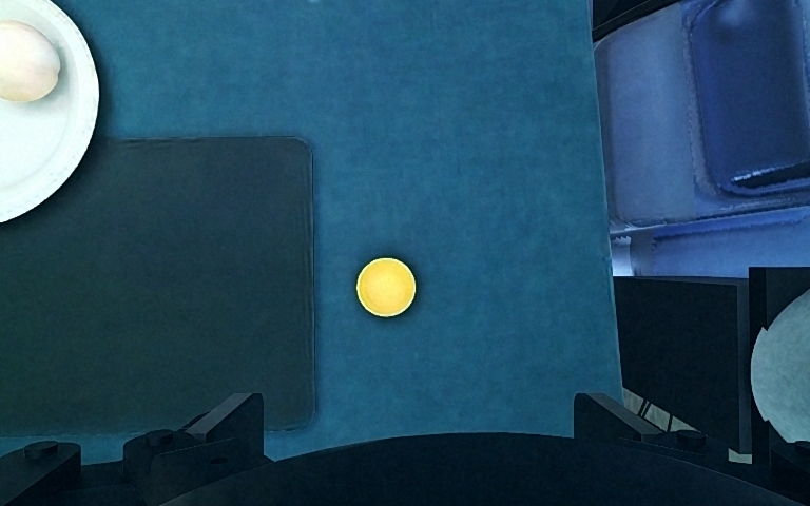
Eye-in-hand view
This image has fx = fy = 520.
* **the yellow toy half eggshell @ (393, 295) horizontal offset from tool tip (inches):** left 0.5
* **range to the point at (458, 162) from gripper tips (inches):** 12.4
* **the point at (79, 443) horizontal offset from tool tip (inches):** left 10.8
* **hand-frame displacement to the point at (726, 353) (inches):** right 10.7, down 1.3, forward 11.8
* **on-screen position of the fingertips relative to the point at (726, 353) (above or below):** below
